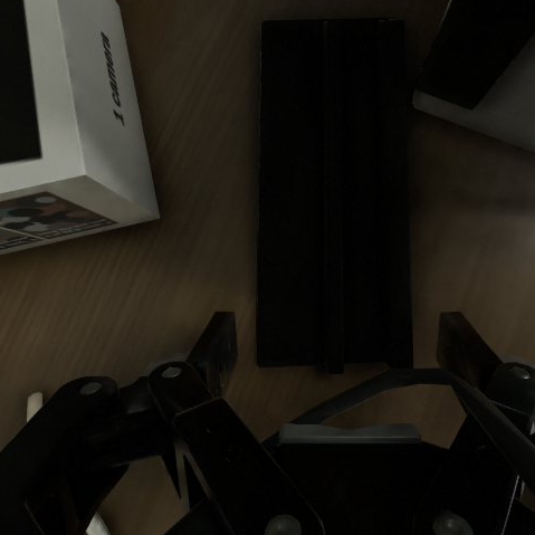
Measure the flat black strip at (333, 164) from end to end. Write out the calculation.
True size ≈ 15.7 cm
Edges: (333, 19), (333, 374)
Size in pixels = 374 - 19 = 355 px
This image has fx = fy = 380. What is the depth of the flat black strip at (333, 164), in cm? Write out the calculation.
Distance from the camera = focal length · true size / size in pixels = 380 · 15.7 / 355 = 16.8 cm
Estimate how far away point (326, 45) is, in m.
0.174
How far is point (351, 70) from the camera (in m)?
0.177
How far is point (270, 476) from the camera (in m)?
0.066
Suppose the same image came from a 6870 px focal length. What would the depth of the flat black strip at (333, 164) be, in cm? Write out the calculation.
Distance from the camera = focal length · true size / size in pixels = 6870 · 15.7 / 355 = 303.8 cm
